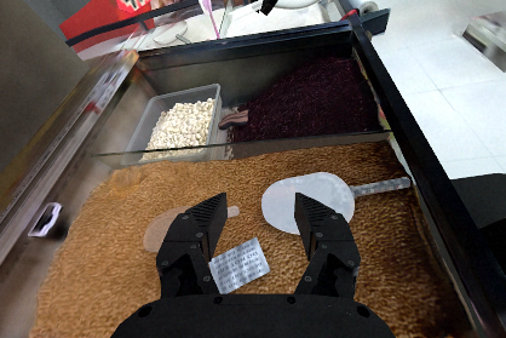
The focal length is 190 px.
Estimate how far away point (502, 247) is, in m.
0.495
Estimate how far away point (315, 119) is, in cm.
54.8
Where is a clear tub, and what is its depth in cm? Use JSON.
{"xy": [165, 104], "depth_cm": 75.4}
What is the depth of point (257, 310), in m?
0.061
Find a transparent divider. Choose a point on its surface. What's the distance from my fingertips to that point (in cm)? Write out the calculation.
Where the fingertips would meet: at (260, 202), depth ≈ 20.0 cm
Transparent divider: at (207, 155), depth ≈ 50.1 cm
Forward = object depth − fingertip depth = 50.1 − 20.0 = 30.1 cm
Right of the fingertips ≈ -14.2 cm
Down from the fingertips ≈ -7.7 cm
Total distance = √(forward² + right² + down²) = √(30.1² + (-14.2)² + (-7.7)²) = 34.2 cm
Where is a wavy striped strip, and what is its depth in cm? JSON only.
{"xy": [242, 118], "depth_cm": 71.0}
